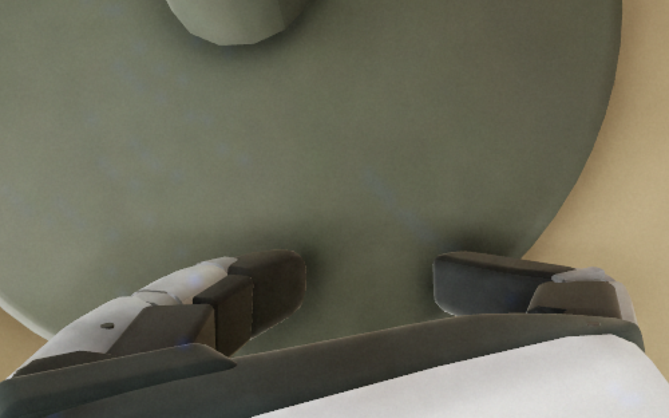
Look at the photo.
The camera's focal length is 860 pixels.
need distance point (270,105) to point (297,208)
(in inches)
1.1
Tell me the distance from the viewpoint to point (204,27). (in inches)
8.6
Give the depth of point (270,105) relative to the camera. (in inches)
9.1
Estimate the real-world distance between point (377,367) and point (137,35). (in inches)
5.9
Compare the depth of point (646,194) and point (377,367); which is closer to the camera?
point (377,367)
Can you tell how far point (297,208) is from the camera (inches)?
9.1
Need depth of point (137,35) from the camera. (in inches)
9.3
Tell me the distance from the camera to point (380,192). (in inches)
9.0
